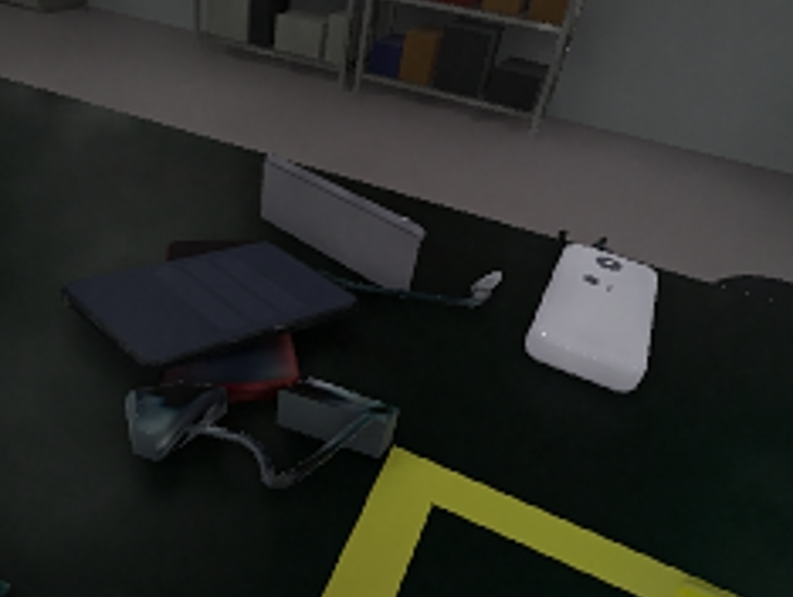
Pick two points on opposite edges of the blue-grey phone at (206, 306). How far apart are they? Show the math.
Physical span ≈ 16.1 cm
Endpoints: (94, 330), (332, 281)
Apparent span = √((332 − 94)² + (330 − 281)²) = 243 px
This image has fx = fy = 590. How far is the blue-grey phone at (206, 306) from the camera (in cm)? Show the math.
Depth = focal length × physical span ÷ apparent span = 590 × 16.1 ÷ 243 = 39.1 cm
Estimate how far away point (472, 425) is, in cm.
35.8
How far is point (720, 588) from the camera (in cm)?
28.7
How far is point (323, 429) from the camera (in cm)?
32.8
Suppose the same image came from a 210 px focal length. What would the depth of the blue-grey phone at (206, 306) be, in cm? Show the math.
Depth = focal length × physical span ÷ apparent span = 210 × 16.1 ÷ 243 = 13.9 cm
